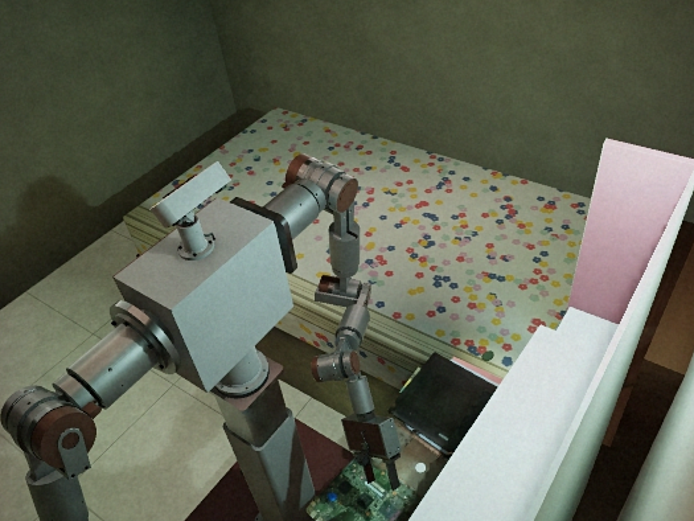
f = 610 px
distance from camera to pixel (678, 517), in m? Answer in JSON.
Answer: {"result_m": 0.55}
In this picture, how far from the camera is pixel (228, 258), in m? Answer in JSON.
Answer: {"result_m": 1.18}
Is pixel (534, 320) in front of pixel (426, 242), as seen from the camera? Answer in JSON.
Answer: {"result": true}
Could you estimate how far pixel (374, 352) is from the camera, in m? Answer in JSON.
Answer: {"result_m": 2.16}
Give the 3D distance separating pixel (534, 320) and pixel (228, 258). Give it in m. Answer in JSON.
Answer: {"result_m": 1.26}
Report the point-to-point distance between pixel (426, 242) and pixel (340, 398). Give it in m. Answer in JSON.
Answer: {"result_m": 0.75}
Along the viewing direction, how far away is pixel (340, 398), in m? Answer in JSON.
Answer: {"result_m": 2.56}
